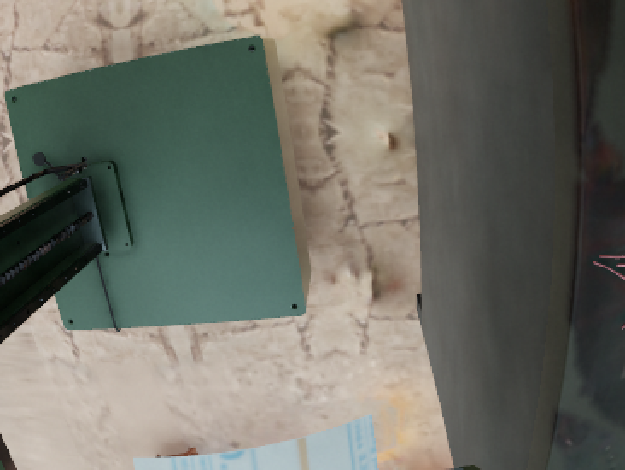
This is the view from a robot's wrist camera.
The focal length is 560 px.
Tell me if the point at (x=258, y=281) is nearer to the camera than 150 centimetres. True or false?
Answer:
True
If you measured from the camera, would the point at (x=537, y=151) or the point at (x=499, y=209) be closer?
Answer:
The point at (x=537, y=151)
Let me check the distance from the point at (x=516, y=335) to the point at (x=258, y=281). No need to be exact. Write numbers in words.
Answer:
Sixty-three centimetres
Find the distance between the point at (x=516, y=335) and the camera. No need to be exact. Write numbers in words.
Answer:
Forty-five centimetres
Tell me the distance from the camera to the point at (x=345, y=450). No need to be exact. Write numbers in words.
Answer:
Eleven centimetres
